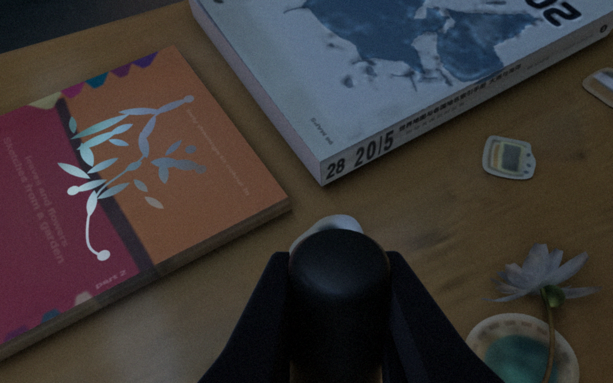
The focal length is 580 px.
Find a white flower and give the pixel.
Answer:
(546,273)

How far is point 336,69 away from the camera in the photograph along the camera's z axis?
408 millimetres

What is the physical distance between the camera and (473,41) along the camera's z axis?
424 mm

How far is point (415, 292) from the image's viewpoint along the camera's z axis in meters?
0.097

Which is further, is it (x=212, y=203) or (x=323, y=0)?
(x=323, y=0)

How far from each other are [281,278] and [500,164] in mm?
330

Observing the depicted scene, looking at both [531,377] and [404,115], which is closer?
[531,377]

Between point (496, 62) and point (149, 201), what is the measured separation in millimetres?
258

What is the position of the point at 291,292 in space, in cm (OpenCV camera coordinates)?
(-0.3, 1.8, 10.3)

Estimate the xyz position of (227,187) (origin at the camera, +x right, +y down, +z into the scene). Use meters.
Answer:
(-0.051, -0.003, 0.372)

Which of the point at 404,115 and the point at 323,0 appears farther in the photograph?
the point at 323,0

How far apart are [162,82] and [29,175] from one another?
4.42 inches

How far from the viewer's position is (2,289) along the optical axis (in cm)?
33.2

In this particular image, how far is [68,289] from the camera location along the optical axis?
332mm

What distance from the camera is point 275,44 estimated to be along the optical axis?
0.419 m

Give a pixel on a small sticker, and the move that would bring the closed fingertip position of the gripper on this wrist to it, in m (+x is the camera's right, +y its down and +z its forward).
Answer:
[500, 153], offset (0.130, -0.043, 0.288)

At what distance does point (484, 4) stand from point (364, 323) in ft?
1.324

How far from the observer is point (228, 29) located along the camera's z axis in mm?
423

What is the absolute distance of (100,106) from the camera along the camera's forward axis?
16.15 inches
